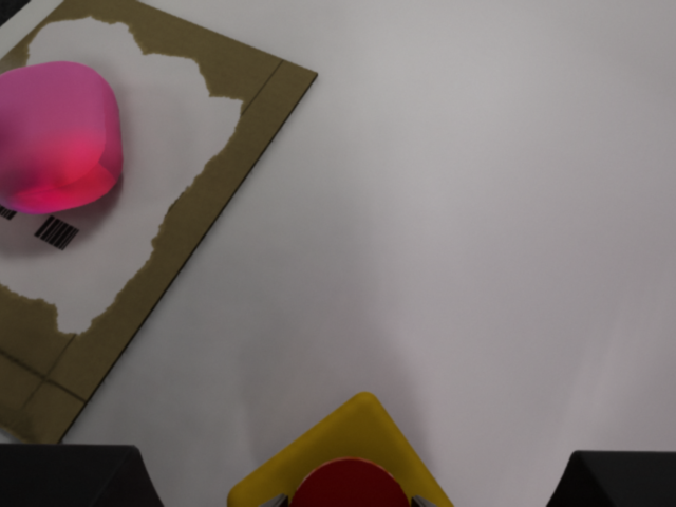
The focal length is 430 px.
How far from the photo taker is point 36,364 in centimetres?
24.4

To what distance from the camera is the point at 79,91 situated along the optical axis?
270mm

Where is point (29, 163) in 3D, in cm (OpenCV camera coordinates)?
(-17.4, -5.1, 24.9)

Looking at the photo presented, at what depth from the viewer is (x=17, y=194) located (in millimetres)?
250

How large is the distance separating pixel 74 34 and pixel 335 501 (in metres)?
0.379

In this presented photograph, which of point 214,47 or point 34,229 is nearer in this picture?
point 34,229

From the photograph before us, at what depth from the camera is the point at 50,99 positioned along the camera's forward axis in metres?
0.267

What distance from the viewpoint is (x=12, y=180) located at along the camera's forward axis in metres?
0.248

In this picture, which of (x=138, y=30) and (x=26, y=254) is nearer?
(x=26, y=254)

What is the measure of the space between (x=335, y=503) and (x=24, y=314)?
0.221 metres

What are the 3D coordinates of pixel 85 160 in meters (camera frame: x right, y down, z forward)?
(-0.146, -0.054, 0.254)

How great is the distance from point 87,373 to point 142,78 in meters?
0.210

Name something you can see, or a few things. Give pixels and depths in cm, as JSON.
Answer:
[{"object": "pink rounded block", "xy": [30, 149], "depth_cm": 25.3}]

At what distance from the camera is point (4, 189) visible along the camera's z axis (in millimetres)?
249

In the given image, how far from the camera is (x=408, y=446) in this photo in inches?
6.66

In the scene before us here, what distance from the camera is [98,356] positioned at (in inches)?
9.63

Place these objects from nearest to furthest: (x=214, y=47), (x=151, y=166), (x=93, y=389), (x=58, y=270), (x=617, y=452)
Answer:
(x=617, y=452), (x=93, y=389), (x=58, y=270), (x=151, y=166), (x=214, y=47)

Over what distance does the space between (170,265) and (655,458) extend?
257 millimetres
